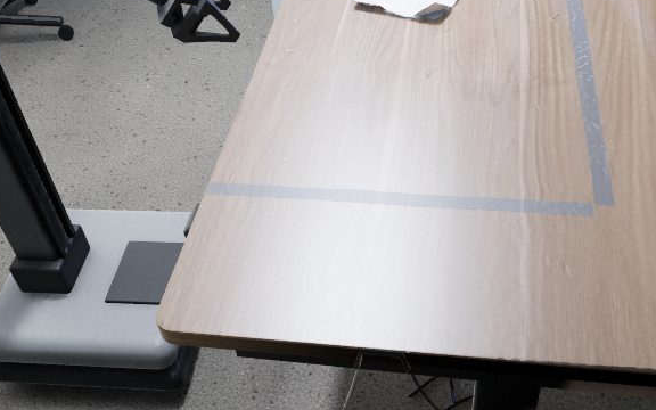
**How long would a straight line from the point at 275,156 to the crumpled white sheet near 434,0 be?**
About 44 cm apart.

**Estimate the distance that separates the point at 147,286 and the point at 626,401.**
Close to 115 cm.

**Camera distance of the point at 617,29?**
Its depth is about 119 cm.

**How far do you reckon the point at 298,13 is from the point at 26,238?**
approx 90 cm

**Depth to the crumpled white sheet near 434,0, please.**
Approximately 128 cm.

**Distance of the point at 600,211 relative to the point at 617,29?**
Around 40 cm, point to point.

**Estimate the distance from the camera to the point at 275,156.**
About 103 cm from the camera.

